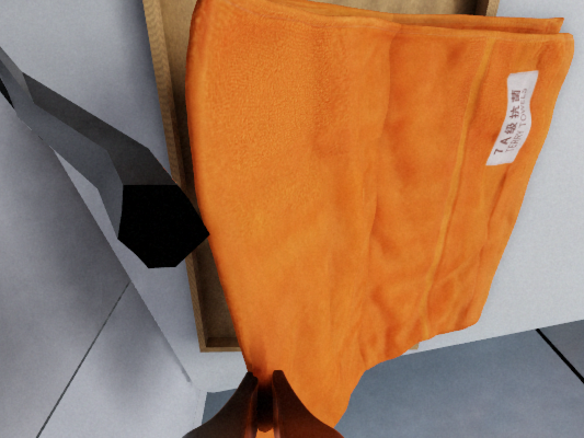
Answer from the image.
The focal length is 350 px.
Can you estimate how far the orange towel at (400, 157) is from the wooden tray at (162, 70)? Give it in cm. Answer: 20.7
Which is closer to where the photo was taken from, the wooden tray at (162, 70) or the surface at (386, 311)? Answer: wooden tray at (162, 70)
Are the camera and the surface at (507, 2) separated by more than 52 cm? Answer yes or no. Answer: no
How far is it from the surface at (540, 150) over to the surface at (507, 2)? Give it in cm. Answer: 13.5
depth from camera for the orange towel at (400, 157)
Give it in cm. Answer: 28.8
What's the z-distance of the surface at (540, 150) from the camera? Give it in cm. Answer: 34.5
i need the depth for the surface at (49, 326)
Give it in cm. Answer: 29.2
